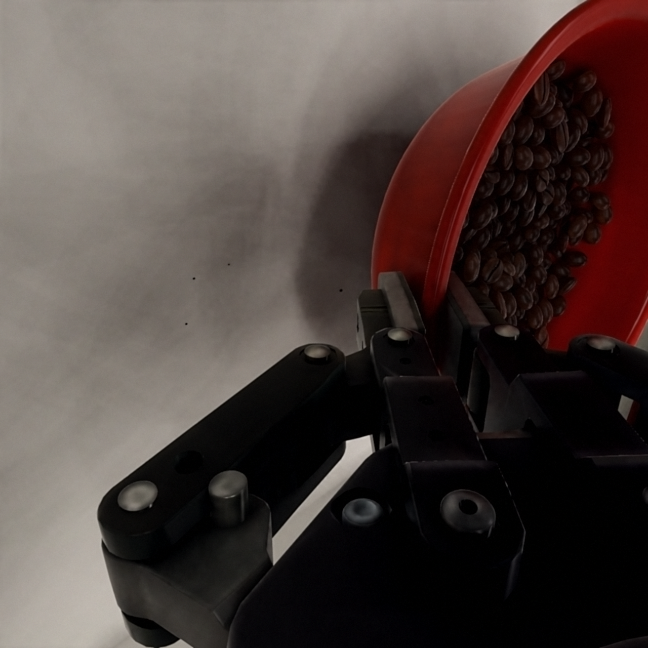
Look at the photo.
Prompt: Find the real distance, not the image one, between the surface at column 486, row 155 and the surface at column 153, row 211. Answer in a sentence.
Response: It's about 93 millimeters.

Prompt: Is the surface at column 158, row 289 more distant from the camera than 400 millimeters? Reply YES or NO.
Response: NO

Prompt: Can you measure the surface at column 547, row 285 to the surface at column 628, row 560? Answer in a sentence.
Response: The distance is about 195 millimeters.

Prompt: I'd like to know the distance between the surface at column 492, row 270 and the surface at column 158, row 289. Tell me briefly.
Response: Around 124 millimeters.

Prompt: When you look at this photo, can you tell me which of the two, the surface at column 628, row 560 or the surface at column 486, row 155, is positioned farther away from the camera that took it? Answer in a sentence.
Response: The surface at column 486, row 155 is farther.

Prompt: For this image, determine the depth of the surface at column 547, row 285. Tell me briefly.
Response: 252 millimeters from the camera.

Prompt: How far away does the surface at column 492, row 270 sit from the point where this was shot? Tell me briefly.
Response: Close to 223 millimeters.

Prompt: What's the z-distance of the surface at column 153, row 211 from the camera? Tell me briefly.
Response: About 167 millimeters from the camera.

